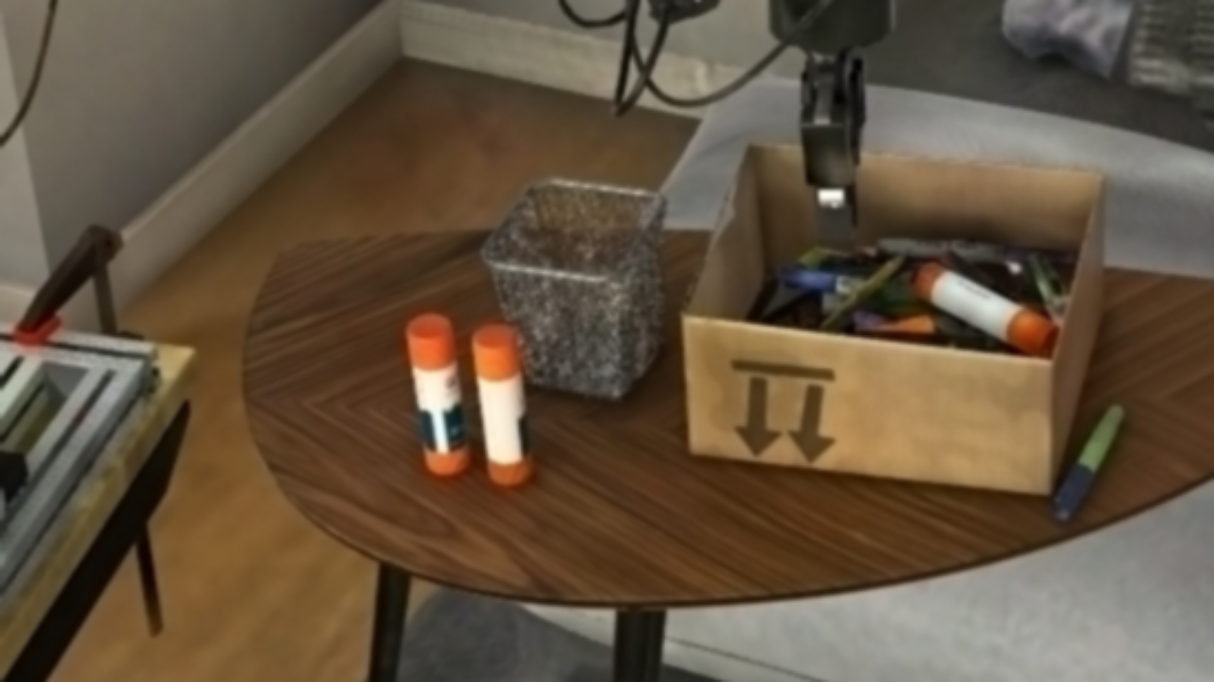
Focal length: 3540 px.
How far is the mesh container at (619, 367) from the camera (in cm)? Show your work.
Real size: about 13.7 cm
Opposite edges: (569, 392), (576, 179)
Size in the image = sqrt((576 - 569)^2 + (392 - 179)^2) = 213 px
Depth = focal length * real size / size in the image = 3540 * 13.7 / 213 = 227.7 cm
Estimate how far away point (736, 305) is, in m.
2.290
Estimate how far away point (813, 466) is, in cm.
218.7
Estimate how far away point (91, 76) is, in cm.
399.7
